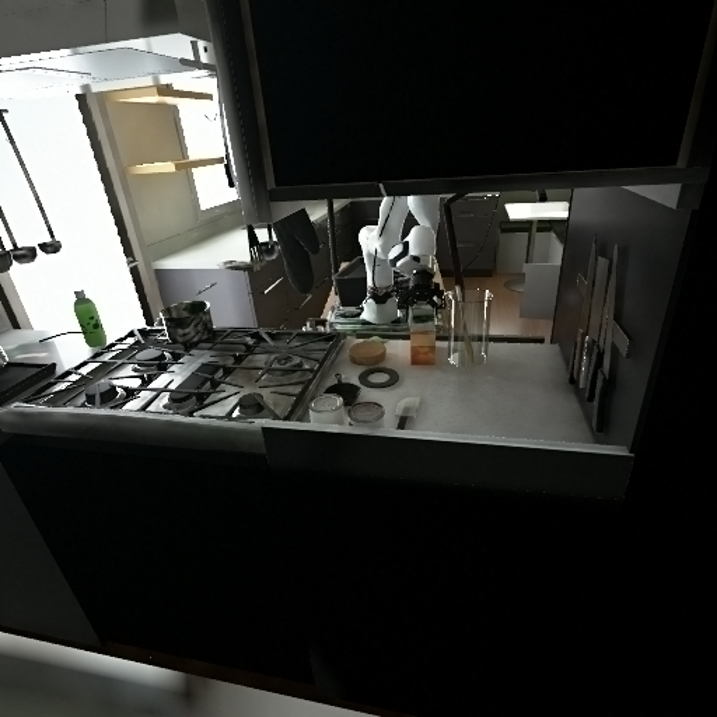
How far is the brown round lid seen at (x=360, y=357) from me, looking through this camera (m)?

approx. 1.312 m

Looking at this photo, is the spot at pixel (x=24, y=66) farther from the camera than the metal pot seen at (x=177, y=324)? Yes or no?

no

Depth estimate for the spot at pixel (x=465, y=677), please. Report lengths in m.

approx. 1.150 m

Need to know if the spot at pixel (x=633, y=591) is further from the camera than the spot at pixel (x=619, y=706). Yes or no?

no

